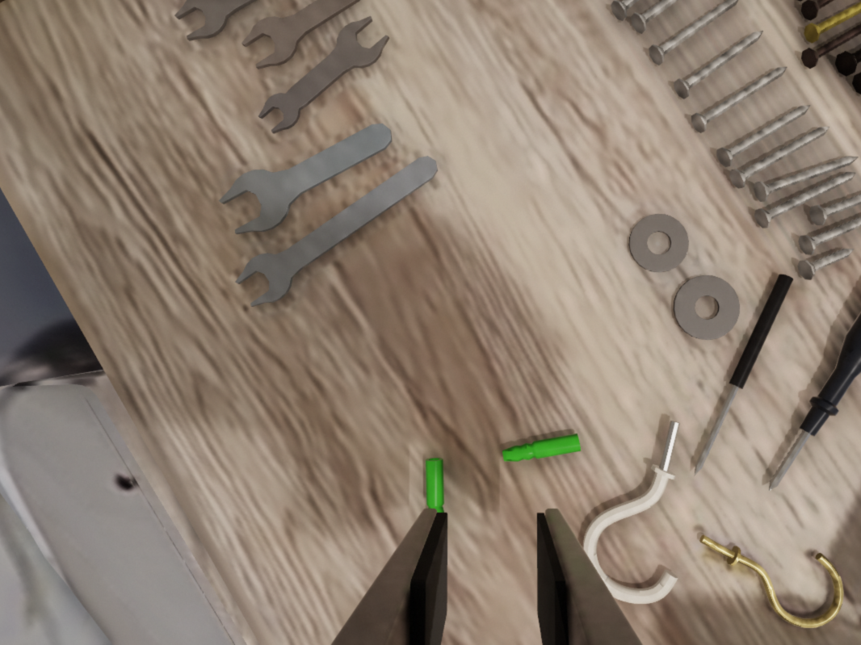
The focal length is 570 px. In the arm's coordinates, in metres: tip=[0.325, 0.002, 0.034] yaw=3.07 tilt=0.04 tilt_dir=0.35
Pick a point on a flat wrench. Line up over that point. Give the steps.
Flat wrench: at (277, 198)
Spot straight below the gripper: (497, 513)
Error right in the picture ≈ -0.084 m
Error up in the picture ≈ 0.118 m
Picture right, in the arm's axes = (cos(yaw), sin(yaw)) = (cos(3.07), sin(3.07)) = (-0.997, 0.072)
Picture up, in the arm's axes = (-sin(yaw), cos(yaw)) = (-0.072, -0.997)
Move = error right * picture right + error up * picture up = -0.084 * (-0.997, 0.072) + 0.118 * (-0.072, -0.997) = (0.075, -0.124) m
New position = tip + move = (0.325, 0.002) + (0.075, -0.124) = (0.400, -0.122) m
Length of the move = sqrt(0.075^2 + (-0.124)^2) = 0.145 m
Lined up already (within 0.02 m)? 0.145 >= 0.02, so no
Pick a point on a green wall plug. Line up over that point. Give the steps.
Green wall plug: at (434, 463)
Spot straight below the gripper: (497, 513)
Error right in the picture ≈ -0.022 m
Error up in the picture ≈ 0.019 m
Picture right, in the arm's axes = (cos(yaw), sin(yaw)) = (cos(3.07), sin(3.07)) = (-0.997, 0.072)
Picture up, in the arm's axes = (-sin(yaw), cos(yaw)) = (-0.072, -0.997)
Move = error right * picture right + error up * picture up = -0.022 * (-0.997, 0.072) + 0.019 * (-0.072, -0.997) = (0.021, -0.021) m
New position = tip + move = (0.325, 0.002) + (0.021, -0.021) = (0.346, -0.019) m
Length of the move = sqrt(0.021^2 + (-0.021)^2) = 0.030 m
Lined up already (within 0.02 m)? 0.030 >= 0.02, so no
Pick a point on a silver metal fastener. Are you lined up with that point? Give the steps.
Silver metal fastener: at (753, 139)
Spot straight below the gripper: (497, 513)
Error right in the picture ≈ 0.095 m
Error up in the picture ≈ 0.137 m
Picture right, in the arm's axes = (cos(yaw), sin(yaw)) = (cos(3.07), sin(3.07)) = (-0.997, 0.072)
Picture up, in the arm's axes = (-sin(yaw), cos(yaw)) = (-0.072, -0.997)
Move = error right * picture right + error up * picture up = 0.095 * (-0.997, 0.072) + 0.137 * (-0.072, -0.997) = (-0.105, -0.130) m
New position = tip + move = (0.325, 0.002) + (-0.105, -0.130) = (0.220, -0.128) m
Length of the move = sqrt((-0.105)^2 + (-0.130)^2) = 0.167 m
Lined up (within 0.02 m)? 0.167 >= 0.02, so no
